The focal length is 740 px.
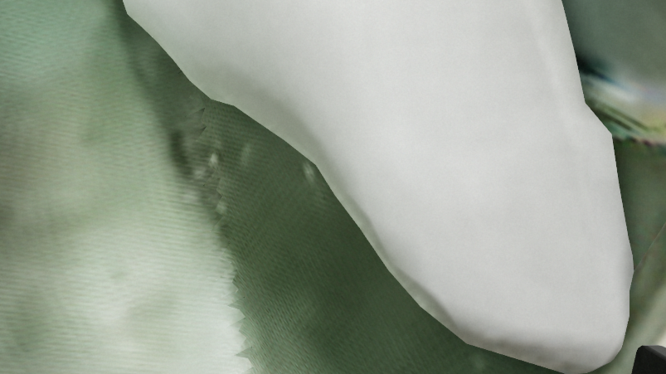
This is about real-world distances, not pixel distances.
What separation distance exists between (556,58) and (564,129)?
1.4cm

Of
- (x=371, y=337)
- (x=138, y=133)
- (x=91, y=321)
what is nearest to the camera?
(x=371, y=337)

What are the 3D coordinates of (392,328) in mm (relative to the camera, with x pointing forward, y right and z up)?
(204, 17, -39)

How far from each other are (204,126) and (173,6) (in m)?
0.072

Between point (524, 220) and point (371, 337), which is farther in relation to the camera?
point (371, 337)

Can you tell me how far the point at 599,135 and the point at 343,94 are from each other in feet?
0.171

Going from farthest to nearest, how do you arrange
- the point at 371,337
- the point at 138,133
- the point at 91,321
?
1. the point at 138,133
2. the point at 91,321
3. the point at 371,337

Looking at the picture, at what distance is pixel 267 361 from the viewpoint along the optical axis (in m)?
0.247

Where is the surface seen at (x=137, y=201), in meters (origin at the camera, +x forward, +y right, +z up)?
(0.253, -0.068, -0.005)

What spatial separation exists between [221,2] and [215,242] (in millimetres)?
105

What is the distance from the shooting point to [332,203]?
0.731 ft

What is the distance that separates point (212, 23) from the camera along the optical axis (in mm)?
187

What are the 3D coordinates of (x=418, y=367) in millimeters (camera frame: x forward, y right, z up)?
(197, 23, -49)

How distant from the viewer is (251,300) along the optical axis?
254mm

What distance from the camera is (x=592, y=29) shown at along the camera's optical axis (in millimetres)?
165

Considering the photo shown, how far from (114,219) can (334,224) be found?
79 mm

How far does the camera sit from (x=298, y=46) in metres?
0.160

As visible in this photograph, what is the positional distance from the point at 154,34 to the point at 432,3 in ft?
0.366

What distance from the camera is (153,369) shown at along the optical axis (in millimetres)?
238

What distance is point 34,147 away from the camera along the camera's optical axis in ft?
0.795

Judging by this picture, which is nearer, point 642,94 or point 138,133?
point 642,94

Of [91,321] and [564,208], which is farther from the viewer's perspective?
[91,321]

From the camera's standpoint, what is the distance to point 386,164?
0.499 feet
